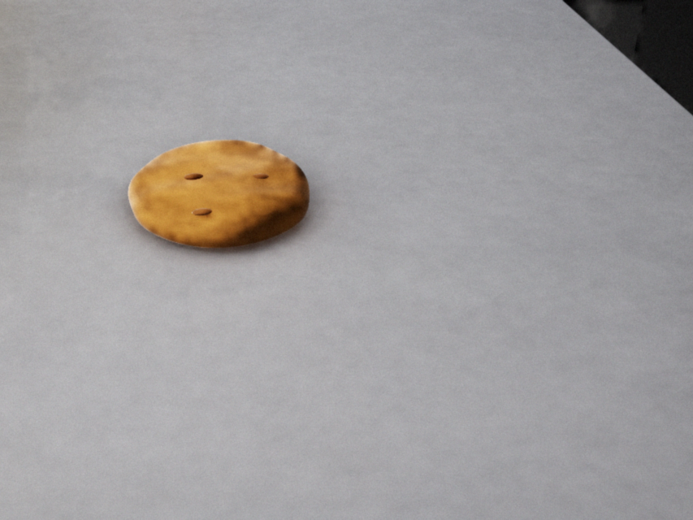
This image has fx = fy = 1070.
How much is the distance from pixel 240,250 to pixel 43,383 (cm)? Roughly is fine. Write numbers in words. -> six centimetres
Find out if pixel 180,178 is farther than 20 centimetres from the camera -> yes
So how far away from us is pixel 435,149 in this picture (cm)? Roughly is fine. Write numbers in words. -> twenty-eight centimetres
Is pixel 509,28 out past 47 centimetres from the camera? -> no
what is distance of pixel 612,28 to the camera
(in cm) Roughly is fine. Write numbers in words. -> sixty-nine centimetres
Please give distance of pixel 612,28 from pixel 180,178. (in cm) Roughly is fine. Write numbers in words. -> fifty-one centimetres
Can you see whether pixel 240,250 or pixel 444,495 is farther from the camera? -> pixel 240,250
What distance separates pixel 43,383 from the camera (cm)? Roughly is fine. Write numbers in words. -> twenty centimetres
